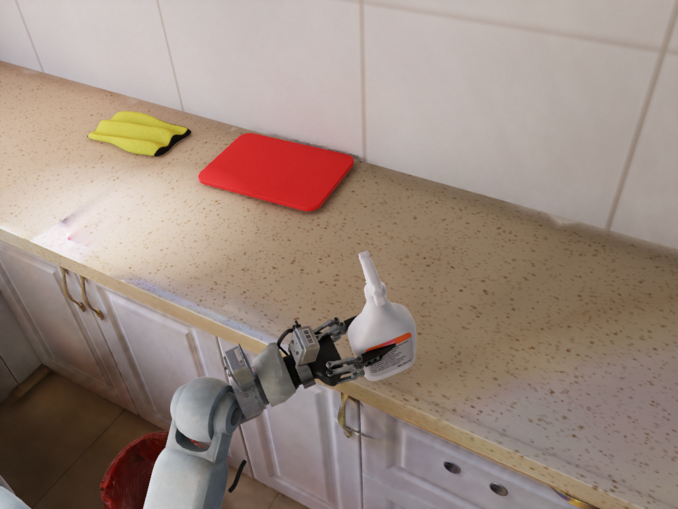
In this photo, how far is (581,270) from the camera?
50.11 inches

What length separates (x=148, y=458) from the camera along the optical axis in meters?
1.635

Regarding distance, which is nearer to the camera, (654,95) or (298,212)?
(654,95)

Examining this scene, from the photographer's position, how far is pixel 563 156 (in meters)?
1.311

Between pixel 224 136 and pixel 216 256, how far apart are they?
49.8cm

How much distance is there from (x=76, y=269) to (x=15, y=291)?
1.730 feet

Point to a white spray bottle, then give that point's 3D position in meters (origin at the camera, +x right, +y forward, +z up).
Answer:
(375, 334), at (0.054, 0.933, -0.119)

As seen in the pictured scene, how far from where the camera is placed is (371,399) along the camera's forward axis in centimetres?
109.2

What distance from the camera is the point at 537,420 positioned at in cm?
102.0

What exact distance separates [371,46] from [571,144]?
48.0 centimetres

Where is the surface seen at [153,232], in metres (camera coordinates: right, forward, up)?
(-0.422, 1.420, 0.049)

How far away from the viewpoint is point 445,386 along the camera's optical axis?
1077 mm

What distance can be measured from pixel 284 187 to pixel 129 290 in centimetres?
43.3

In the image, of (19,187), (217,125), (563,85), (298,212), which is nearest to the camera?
(563,85)

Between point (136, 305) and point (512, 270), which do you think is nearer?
point (512, 270)

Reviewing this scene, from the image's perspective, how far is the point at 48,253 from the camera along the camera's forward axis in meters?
1.404

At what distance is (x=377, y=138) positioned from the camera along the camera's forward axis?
5.026ft

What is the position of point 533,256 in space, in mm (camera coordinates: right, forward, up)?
(407, 1311, -3)

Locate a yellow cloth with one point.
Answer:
[138, 134]

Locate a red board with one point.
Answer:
(296, 164)
